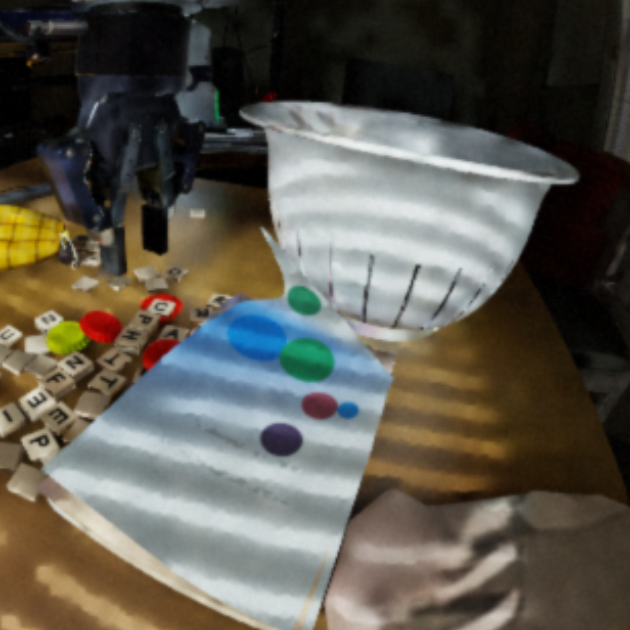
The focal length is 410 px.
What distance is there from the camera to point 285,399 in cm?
21.8

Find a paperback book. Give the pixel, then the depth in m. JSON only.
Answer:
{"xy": [193, 461], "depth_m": 0.172}

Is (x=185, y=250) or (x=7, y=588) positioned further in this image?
(x=185, y=250)

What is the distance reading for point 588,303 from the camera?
0.972 metres

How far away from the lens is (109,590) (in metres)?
0.135

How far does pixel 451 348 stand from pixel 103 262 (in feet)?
0.909

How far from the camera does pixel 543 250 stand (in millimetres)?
1125

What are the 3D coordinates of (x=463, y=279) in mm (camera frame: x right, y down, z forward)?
(94, -20, 245)

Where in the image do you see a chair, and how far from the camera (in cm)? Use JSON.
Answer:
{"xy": [583, 342], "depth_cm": 80.2}

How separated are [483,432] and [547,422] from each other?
2.26 inches

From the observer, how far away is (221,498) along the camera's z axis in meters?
0.163

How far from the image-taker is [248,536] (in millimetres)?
151

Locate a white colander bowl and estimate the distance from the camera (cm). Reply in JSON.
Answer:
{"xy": [383, 209], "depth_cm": 21.9}

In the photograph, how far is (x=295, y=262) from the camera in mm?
290

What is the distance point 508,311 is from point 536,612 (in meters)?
0.298

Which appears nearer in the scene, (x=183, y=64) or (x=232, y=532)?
(x=232, y=532)

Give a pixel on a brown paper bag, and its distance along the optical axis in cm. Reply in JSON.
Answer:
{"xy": [469, 602], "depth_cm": 14.4}

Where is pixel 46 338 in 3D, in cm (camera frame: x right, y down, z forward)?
(-19.2, 2.4, 24.9)

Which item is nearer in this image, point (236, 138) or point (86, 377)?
point (86, 377)

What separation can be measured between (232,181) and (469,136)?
60.3 cm

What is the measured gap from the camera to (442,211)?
21.2cm
